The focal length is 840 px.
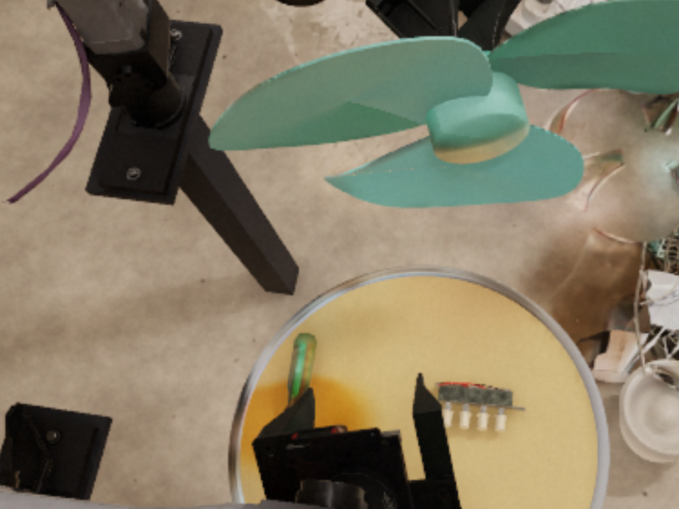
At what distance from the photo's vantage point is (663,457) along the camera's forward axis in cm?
119.4

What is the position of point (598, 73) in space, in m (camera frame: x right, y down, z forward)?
(0.194, -0.136, 0.615)

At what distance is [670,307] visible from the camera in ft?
4.236

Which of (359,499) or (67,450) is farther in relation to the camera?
(67,450)

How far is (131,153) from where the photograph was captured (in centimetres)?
95.3

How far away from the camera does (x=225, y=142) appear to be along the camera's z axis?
24.59 inches

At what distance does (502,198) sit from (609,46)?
205mm

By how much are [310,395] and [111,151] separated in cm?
43.0

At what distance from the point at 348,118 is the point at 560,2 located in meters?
1.016

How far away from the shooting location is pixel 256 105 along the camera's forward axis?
0.564 m

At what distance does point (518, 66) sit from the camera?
591 millimetres

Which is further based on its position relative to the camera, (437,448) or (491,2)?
(491,2)

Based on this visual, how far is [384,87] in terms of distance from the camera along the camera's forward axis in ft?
1.864

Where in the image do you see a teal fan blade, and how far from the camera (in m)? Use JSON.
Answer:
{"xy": [480, 144], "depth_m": 0.618}

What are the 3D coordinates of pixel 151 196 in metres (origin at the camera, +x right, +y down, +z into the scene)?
(-0.200, -0.062, 0.942)

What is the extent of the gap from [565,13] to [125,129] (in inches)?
22.51

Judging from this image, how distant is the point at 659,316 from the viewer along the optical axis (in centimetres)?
127.6

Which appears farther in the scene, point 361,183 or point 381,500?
point 361,183
